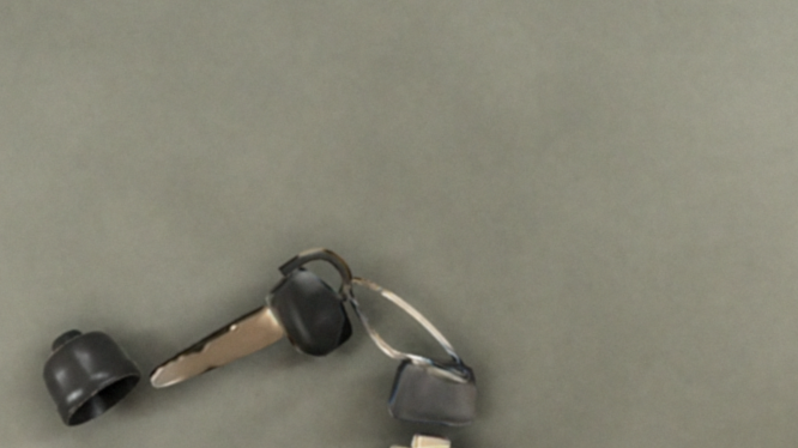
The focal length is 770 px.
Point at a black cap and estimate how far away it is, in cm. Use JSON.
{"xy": [89, 374], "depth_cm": 17.2}
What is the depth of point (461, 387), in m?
0.18
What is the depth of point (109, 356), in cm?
17.6
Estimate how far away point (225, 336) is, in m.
0.17
